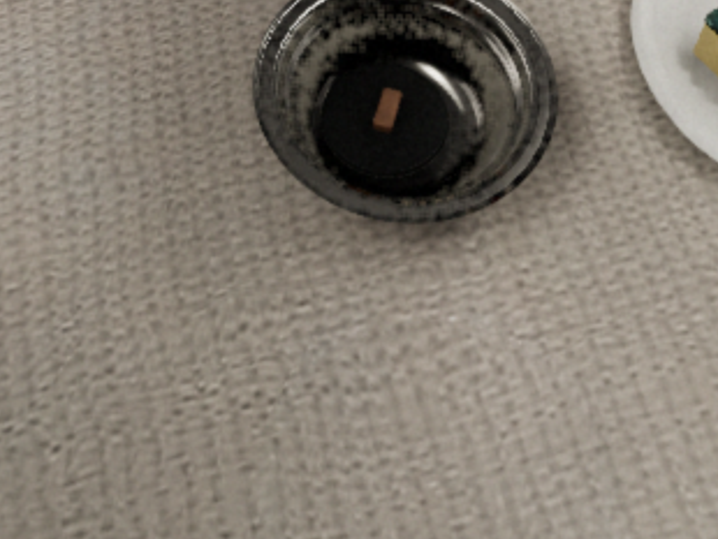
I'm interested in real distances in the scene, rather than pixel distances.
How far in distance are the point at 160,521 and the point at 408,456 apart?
102 mm

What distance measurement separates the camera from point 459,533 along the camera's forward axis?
446 mm

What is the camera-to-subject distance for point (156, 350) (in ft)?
1.527

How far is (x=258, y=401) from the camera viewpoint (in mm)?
460

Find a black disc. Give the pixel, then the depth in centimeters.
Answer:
(374, 137), 49.0 centimeters

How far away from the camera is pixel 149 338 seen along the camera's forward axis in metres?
0.467

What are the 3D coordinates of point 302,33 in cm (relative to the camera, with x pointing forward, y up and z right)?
(48.1, 10.7, -2.6)

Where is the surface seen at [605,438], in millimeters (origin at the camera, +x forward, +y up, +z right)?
(463, -68, 101)

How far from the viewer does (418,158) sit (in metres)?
0.487

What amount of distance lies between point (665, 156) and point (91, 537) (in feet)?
1.000

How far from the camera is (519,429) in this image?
1.518 ft

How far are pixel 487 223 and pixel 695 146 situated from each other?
11.0 cm

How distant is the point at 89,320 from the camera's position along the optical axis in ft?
1.536

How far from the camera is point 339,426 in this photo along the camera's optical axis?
458 mm
